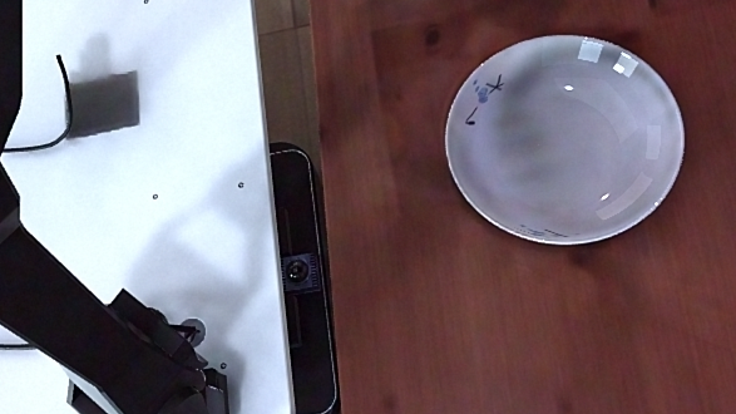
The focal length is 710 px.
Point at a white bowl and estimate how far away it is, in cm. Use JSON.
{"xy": [556, 159], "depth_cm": 57.5}
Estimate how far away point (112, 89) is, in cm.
67.5
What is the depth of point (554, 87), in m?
0.589
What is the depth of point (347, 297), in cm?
58.1
